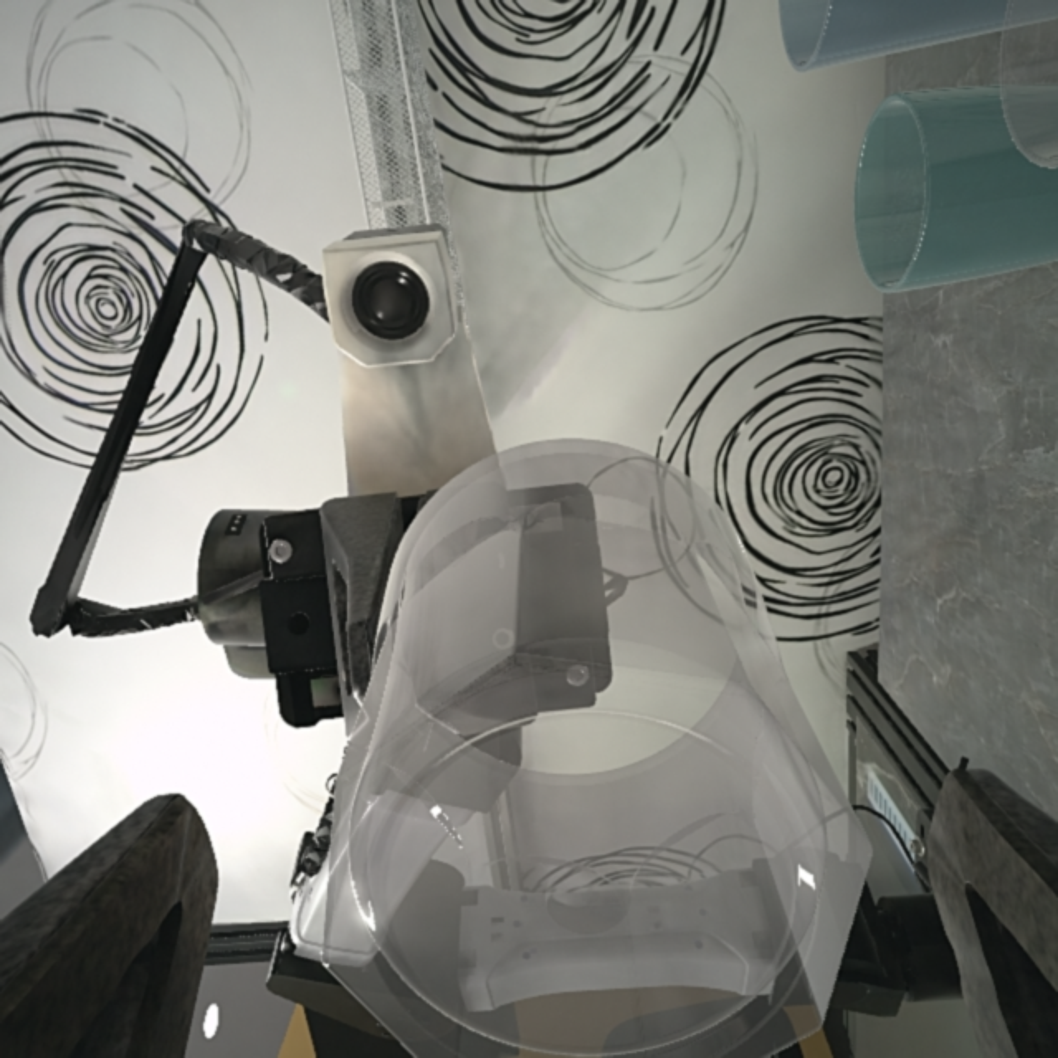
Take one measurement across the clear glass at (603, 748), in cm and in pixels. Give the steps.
True span ≈ 5.7 cm
Opposite edges: (347, 748), (821, 748)
Apparent span = 821 − 347 = 474 px
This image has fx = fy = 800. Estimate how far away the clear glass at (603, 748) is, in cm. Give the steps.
Distance = focal length × true span ÷ apparent span = 800 × 5.7 ÷ 474 = 9.6 cm
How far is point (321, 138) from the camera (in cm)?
69.0
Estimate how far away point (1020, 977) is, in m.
0.086
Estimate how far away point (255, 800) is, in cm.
88.8
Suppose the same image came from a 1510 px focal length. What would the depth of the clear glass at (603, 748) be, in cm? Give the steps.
Distance = focal length × true span ÷ apparent span = 1510 × 5.7 ÷ 474 = 18.2 cm
